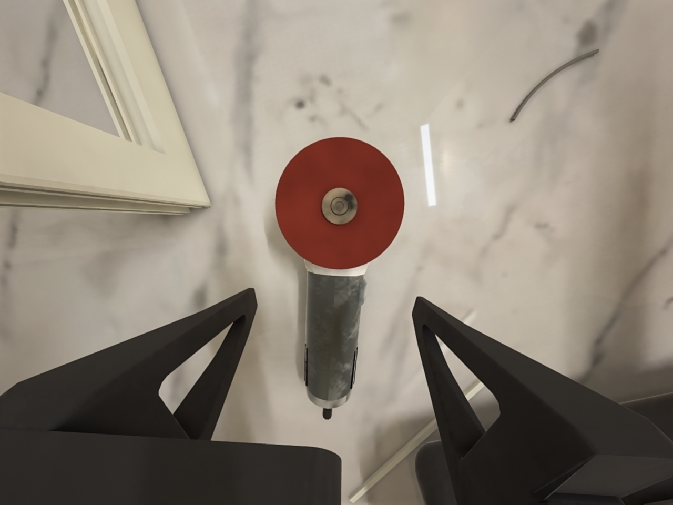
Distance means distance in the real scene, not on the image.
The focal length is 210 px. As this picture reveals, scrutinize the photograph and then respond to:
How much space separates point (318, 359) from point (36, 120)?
0.823 feet

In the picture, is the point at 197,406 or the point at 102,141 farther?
the point at 102,141

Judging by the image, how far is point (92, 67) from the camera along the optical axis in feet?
0.626

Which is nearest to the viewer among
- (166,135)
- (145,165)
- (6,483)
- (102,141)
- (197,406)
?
(6,483)

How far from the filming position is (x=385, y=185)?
6.09 inches

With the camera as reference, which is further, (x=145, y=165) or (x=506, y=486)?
(x=145, y=165)

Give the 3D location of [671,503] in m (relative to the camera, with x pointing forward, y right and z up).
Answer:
(0.168, 0.273, -0.204)

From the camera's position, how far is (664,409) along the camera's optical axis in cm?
21.0

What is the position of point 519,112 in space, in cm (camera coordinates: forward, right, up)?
(22.3, 19.8, 15.2)

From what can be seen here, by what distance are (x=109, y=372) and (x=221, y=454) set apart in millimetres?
36

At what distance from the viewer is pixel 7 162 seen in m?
0.095

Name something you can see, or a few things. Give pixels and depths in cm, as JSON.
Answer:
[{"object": "thin cream strip", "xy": [424, 432], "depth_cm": 28.5}, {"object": "thin curved strand", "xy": [516, 113], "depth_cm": 22.3}]

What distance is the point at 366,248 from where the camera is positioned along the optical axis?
162mm

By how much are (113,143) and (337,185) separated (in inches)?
6.42

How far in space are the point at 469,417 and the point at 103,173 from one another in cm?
24.3

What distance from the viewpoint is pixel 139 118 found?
0.668ft

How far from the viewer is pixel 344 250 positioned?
163mm

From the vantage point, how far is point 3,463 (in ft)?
0.110
